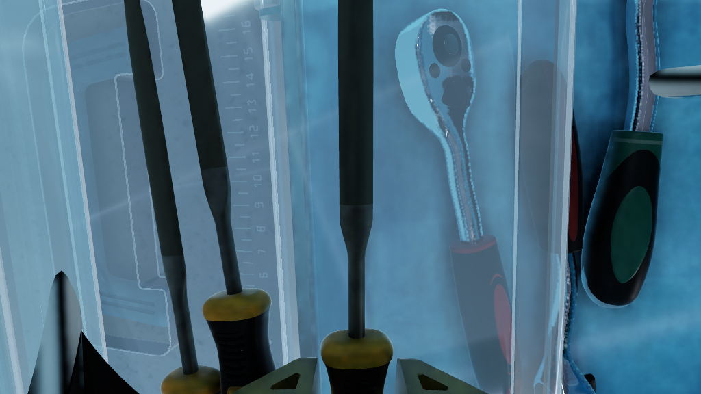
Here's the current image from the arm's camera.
<question>Looking at the image, how far left or right of the fingertips is the ratchet wrench at pixel x=625, y=266 in centimeters? Just the number. Use signs: + is right.</question>
<answer>9.0</answer>
<question>what is distance of the ratchet wrench at pixel x=625, y=266 to the camera
Report lengths in centimeters. Just the number.</question>
<answer>14.5</answer>
